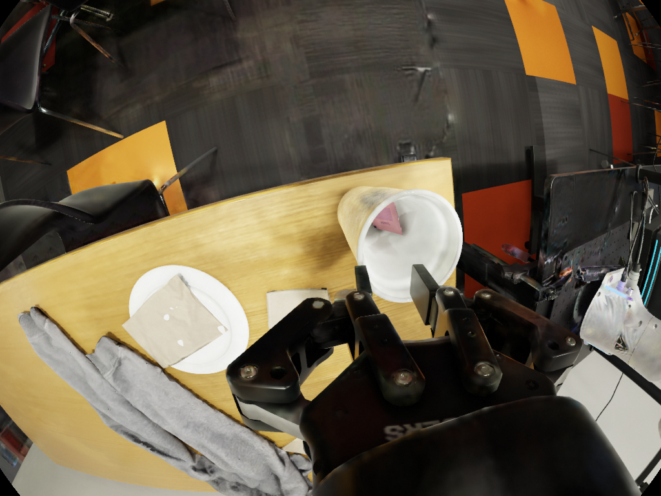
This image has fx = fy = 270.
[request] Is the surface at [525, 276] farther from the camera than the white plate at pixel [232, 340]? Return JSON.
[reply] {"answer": true}
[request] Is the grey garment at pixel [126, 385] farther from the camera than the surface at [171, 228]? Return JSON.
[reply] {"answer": true}
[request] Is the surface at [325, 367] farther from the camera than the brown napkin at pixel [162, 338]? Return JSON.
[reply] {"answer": true}
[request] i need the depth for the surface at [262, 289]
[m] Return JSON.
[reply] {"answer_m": 0.347}
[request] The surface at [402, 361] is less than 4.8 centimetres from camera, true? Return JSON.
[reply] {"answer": false}
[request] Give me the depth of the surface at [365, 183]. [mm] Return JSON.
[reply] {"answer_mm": 325}
